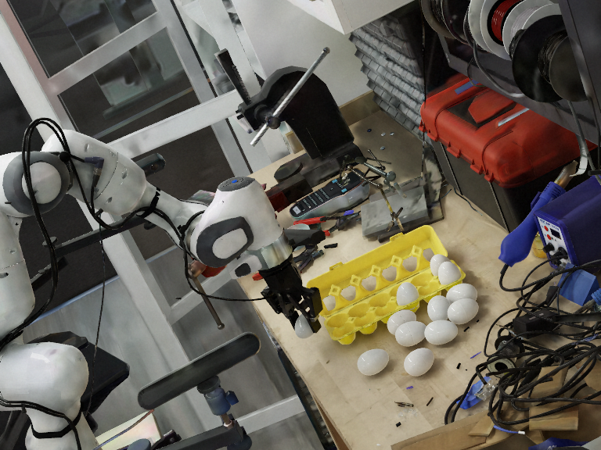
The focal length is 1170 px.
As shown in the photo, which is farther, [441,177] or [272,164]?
[272,164]

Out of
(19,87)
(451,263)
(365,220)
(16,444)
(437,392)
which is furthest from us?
(16,444)

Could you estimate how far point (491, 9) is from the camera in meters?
2.20

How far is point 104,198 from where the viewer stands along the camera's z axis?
2.02 meters

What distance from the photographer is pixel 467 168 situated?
2.50 meters

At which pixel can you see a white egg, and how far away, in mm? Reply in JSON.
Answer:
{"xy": [300, 325], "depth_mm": 2313}

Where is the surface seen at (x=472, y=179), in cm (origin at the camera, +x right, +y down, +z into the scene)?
(36.9, -9.8, 250.7)

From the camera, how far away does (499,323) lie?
2188 mm

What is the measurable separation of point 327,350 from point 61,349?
618mm

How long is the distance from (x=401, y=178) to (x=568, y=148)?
63.6cm

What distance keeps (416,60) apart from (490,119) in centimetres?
31.5

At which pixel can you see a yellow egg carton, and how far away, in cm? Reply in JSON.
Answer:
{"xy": [394, 255], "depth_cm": 247.2}

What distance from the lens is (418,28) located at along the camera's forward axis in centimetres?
265.2

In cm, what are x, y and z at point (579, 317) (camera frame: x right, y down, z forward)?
(43.3, 14.4, 181.2)

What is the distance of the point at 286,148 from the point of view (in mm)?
3256

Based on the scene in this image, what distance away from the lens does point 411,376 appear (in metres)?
2.15

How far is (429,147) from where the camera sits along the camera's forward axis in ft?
9.53

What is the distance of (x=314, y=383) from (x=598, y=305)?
1.820 feet

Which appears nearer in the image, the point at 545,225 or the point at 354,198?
the point at 545,225
